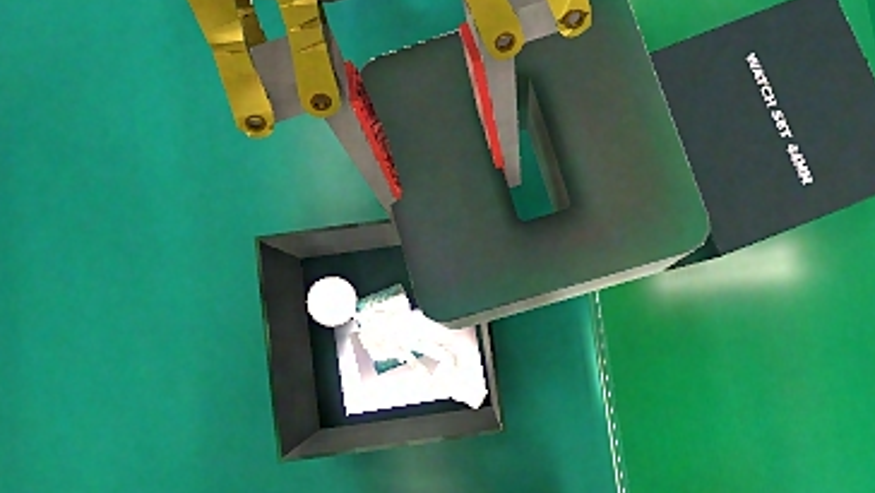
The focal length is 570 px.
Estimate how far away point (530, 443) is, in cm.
33.5
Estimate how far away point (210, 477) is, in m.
0.335
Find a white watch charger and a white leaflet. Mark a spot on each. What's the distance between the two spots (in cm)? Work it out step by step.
White watch charger: pixel (335, 309), depth ~ 32.2 cm
White leaflet: pixel (349, 369), depth ~ 33.5 cm
Difference across the image ~ 3.6 cm
Depth difference = 33.5 - 32.2 = 1.3 cm
Total distance = sqrt(difference across the image**2 + depth difference**2) = sqrt(3.6**2 + 1.3**2) = 3.8 cm
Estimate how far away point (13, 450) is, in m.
0.338
